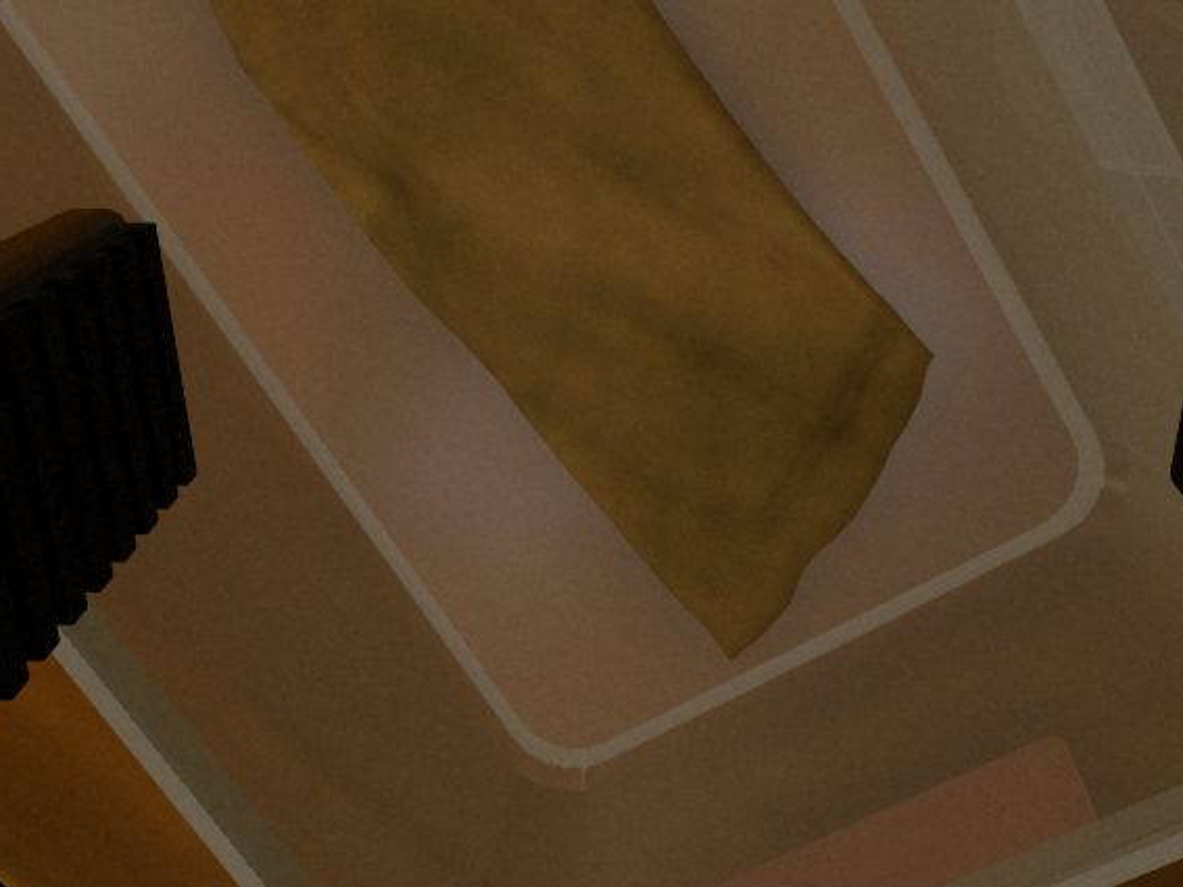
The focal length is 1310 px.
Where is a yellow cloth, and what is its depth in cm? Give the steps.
Position in the image: (591, 142)
Endpoints: (459, 339), (734, 121)
Size in pixels = sqrt((734 - 459)^2 + (339 - 121)^2) = 351 px
Physical size ≈ 4.0 cm
Distance from the camera = focal length * physical size / size in pixels = 1310 * 4.0 / 351 = 14.9 cm
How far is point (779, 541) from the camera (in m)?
0.16
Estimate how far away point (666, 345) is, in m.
0.15
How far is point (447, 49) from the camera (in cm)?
14.1
